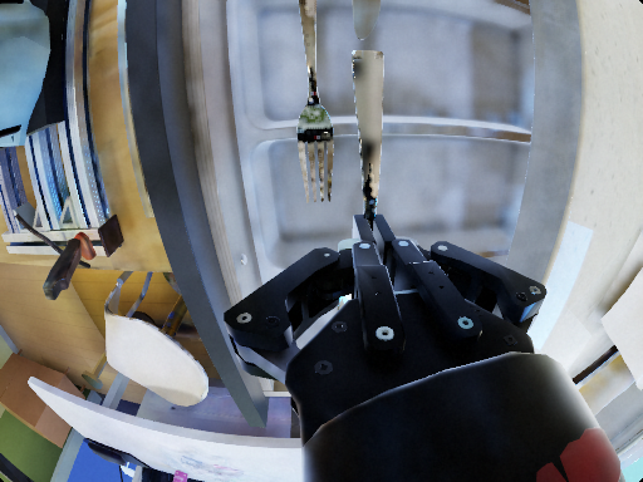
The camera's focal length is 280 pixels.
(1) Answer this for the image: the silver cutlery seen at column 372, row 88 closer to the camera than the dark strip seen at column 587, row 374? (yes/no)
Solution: Yes.
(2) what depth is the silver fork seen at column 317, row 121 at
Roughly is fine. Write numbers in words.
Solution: Eighteen centimetres.
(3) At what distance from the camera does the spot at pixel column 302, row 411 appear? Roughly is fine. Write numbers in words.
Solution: Six centimetres.
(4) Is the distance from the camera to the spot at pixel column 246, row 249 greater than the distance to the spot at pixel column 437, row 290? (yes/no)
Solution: Yes.
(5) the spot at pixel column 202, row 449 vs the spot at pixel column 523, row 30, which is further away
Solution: The spot at pixel column 202, row 449.
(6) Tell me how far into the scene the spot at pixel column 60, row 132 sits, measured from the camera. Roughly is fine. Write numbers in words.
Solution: Nineteen centimetres.
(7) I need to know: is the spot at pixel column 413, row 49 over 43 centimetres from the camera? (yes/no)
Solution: No.
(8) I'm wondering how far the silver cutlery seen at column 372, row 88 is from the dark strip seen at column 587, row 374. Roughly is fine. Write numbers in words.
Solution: Thirty-four centimetres.
